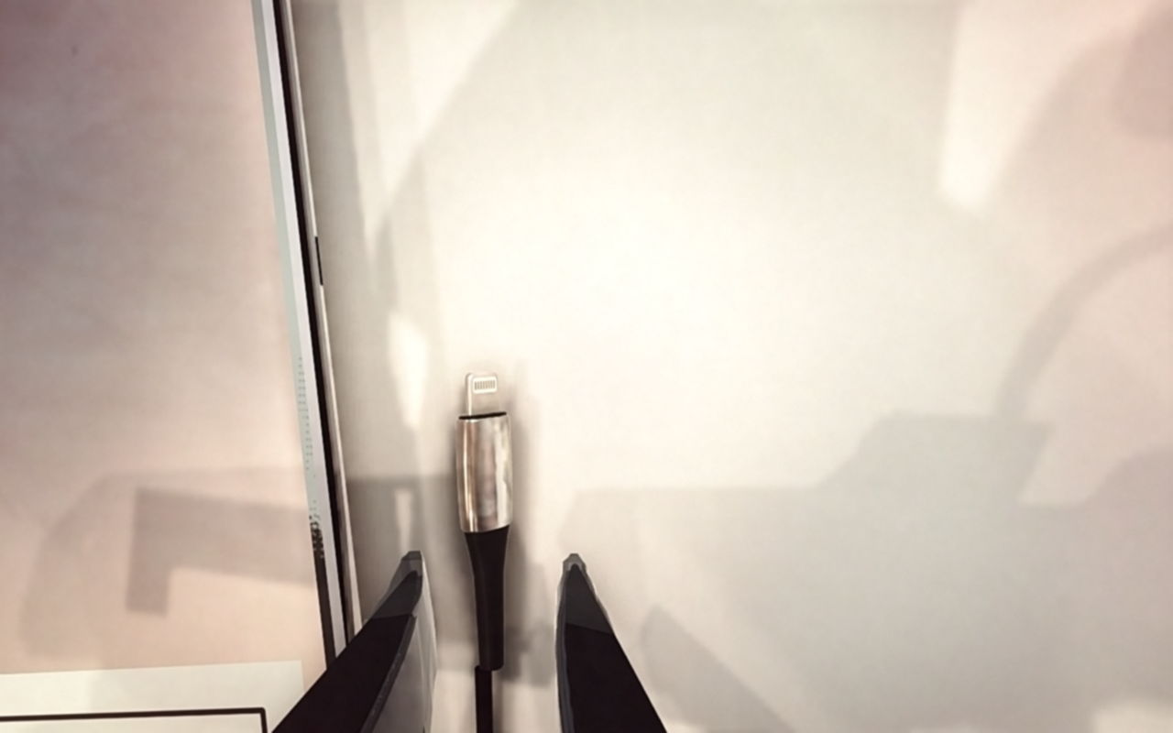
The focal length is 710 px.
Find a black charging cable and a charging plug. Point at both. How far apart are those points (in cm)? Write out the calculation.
Black charging cable: pixel (482, 706), depth ≈ 12.3 cm
Charging plug: pixel (487, 520), depth ≈ 12.0 cm
Difference across the image ≈ 3.3 cm
Depth difference = 12.3 - 12.0 = 0.3 cm
Distance = √(difference across the image² + depth difference²) = √(3.3² + 0.3²) = 3.3 cm
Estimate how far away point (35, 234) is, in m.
0.12
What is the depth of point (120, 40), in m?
0.12
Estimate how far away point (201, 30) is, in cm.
11.6
